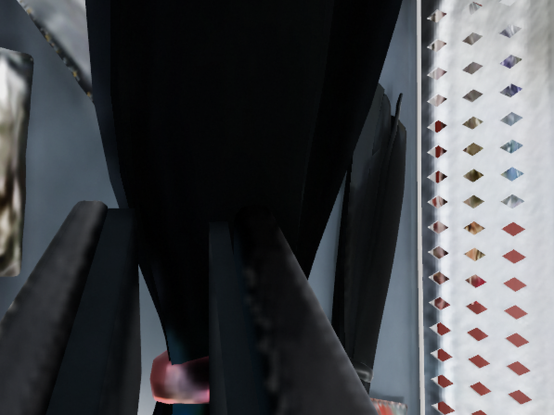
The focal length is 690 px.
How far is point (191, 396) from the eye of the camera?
7.6cm

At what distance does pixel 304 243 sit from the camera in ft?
0.26

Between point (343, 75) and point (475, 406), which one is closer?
point (343, 75)

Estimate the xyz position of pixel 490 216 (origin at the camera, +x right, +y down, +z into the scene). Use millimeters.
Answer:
(92, 4, 308)

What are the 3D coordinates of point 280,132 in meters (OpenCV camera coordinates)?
(0.000, -0.008, 0.073)

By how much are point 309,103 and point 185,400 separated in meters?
0.04

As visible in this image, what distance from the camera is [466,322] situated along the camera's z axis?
1.031 feet

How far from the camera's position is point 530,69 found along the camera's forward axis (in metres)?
0.30

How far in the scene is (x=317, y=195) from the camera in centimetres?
8.0

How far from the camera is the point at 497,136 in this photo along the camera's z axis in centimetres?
30.7

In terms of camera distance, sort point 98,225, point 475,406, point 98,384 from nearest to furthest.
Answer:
1. point 98,384
2. point 98,225
3. point 475,406

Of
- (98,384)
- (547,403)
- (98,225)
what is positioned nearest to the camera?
(98,384)

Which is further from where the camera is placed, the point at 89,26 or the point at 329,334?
the point at 89,26

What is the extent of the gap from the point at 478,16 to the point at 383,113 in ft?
0.23

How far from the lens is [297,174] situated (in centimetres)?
7.5

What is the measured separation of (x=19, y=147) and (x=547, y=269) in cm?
21.9

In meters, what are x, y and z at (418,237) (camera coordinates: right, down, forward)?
(0.067, 0.014, 0.333)

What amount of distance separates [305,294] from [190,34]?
0.03m

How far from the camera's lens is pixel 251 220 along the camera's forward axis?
2.74 inches

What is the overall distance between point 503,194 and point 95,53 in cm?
25.8

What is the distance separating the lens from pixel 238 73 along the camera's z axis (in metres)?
0.07

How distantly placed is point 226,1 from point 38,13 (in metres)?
0.11

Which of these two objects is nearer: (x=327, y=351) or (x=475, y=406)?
(x=327, y=351)
